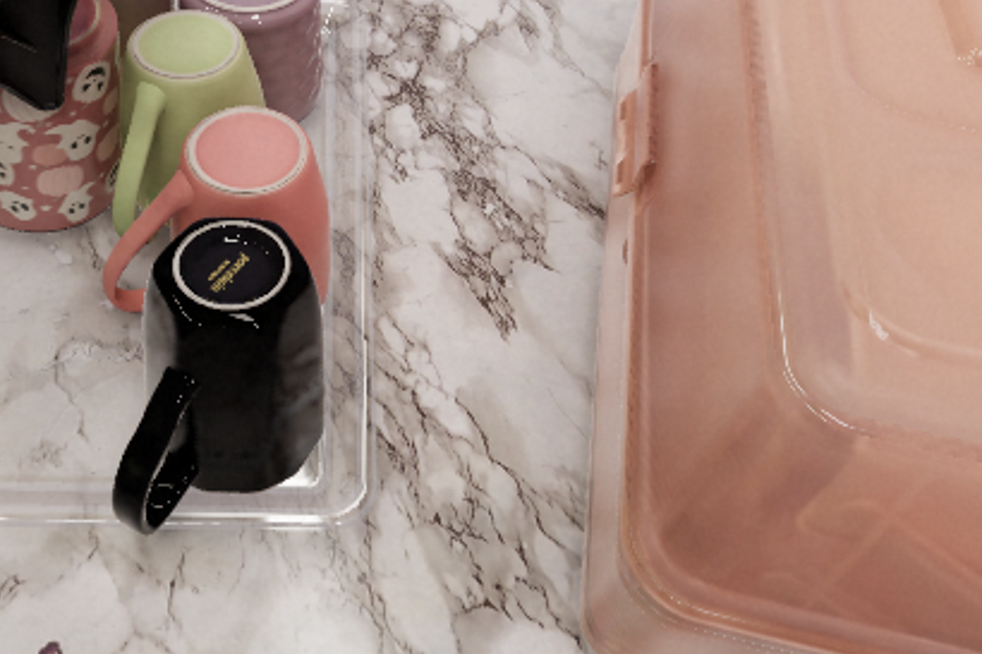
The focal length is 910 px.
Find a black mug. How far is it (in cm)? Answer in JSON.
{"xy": [264, 298], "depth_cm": 35.0}
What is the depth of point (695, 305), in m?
0.306
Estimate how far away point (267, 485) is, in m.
0.411
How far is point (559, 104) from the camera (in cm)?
61.3
